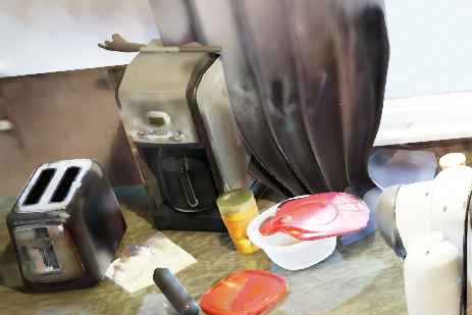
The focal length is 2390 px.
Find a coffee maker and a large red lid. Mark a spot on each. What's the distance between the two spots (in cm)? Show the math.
Coffee maker: at (180, 181), depth ≈ 499.0 cm
Large red lid: at (338, 208), depth ≈ 486.3 cm
Offset in the image plane ≈ 34.6 cm
Depth offset = 499.0 - 486.3 = 12.7 cm
Distance = √(offset in the image plane² + depth offset²) = √(34.6² + 12.7²) = 36.9 cm
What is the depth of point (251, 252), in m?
4.952
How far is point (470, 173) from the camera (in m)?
3.968
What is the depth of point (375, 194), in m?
5.003
